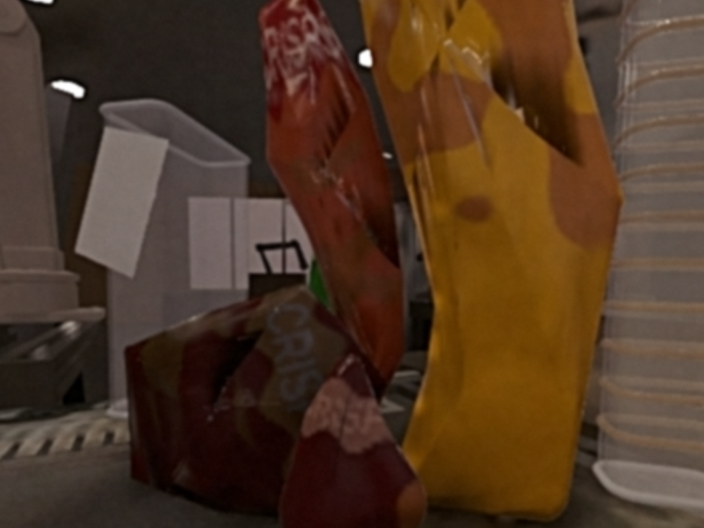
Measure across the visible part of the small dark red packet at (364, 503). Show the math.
True size ≈ 3.1 cm
Opposite edges: (285, 479), (422, 521)
Size in pixels = √((422 − 285)² + (521 − 479)²) = 143 px
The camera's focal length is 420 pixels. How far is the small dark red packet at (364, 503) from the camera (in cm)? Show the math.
Depth = focal length × true size / size in pixels = 420 × 3.1 / 143 = 9.1 cm
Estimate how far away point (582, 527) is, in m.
0.127
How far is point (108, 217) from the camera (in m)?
0.196
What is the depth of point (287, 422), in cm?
12.4
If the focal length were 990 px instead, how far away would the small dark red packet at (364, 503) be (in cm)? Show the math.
Depth = focal length × true size / size in pixels = 990 × 3.1 / 143 = 21.5 cm
